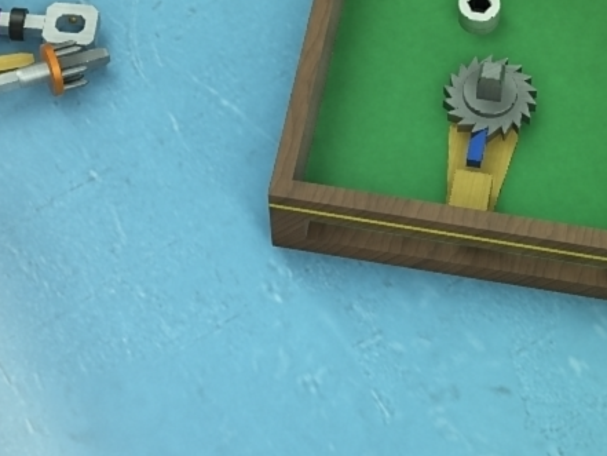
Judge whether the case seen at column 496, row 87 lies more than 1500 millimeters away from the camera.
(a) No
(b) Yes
(a) No

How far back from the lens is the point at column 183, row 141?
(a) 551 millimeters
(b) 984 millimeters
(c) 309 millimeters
(b) 984 millimeters

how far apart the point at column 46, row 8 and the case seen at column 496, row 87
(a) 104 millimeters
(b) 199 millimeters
(b) 199 millimeters

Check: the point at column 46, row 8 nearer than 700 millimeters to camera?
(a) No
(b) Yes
(a) No

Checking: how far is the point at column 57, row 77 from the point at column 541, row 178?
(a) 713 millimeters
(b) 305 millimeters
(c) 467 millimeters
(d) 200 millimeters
(d) 200 millimeters

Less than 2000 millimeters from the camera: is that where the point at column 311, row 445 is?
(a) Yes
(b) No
(a) Yes

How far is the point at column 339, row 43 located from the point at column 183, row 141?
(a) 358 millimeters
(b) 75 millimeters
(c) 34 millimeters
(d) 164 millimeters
(b) 75 millimeters

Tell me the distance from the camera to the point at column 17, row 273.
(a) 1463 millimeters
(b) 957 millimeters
(b) 957 millimeters

